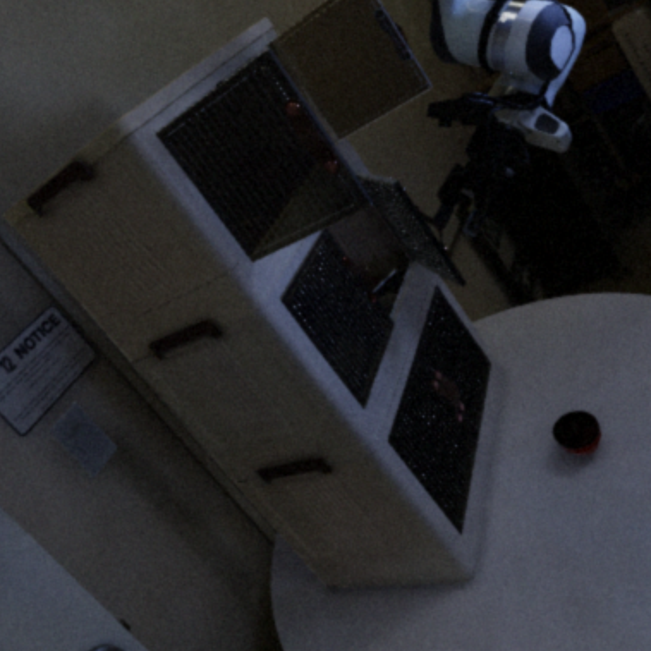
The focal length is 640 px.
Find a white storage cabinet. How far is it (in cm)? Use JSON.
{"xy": [433, 528], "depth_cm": 92.1}
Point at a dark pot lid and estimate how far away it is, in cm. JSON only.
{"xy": [571, 423], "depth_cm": 100.9}
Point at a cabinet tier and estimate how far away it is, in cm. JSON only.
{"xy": [282, 143], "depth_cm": 71.9}
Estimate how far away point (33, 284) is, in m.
1.143
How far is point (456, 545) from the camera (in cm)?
94.1
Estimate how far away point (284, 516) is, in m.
1.041
